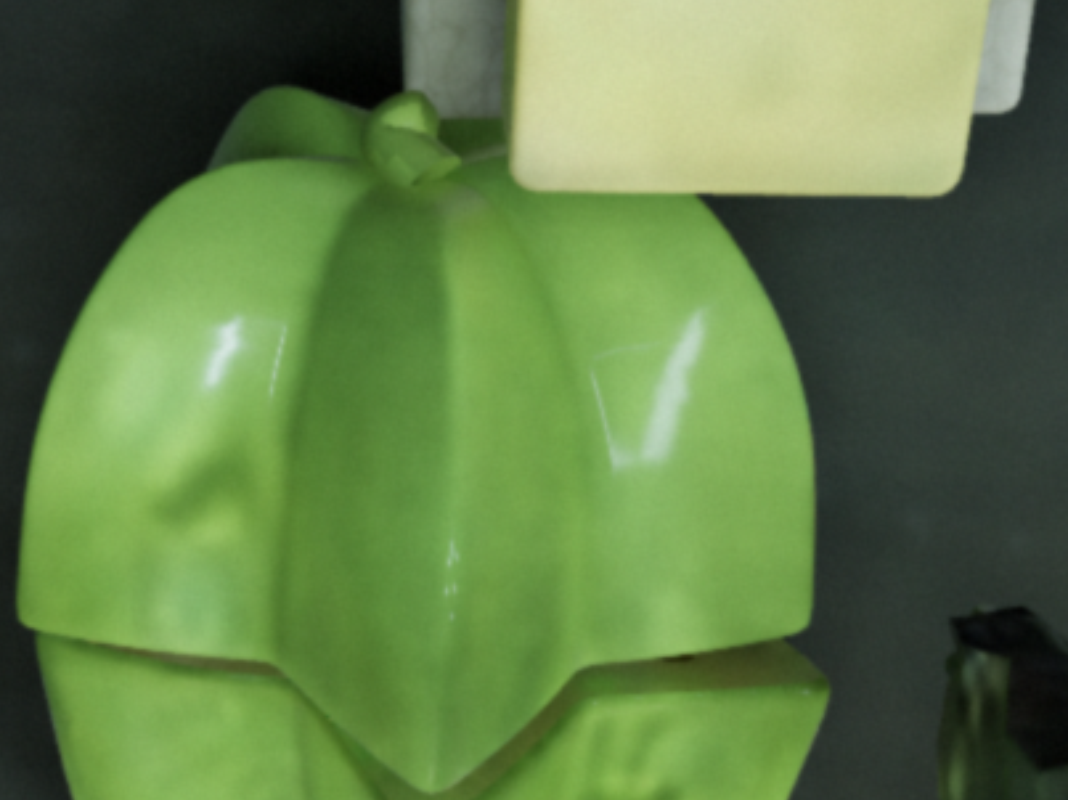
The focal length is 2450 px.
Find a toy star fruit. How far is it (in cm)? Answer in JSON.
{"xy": [425, 353], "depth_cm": 13.5}
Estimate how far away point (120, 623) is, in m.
0.152
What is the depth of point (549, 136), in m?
0.134
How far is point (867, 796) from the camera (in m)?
0.199
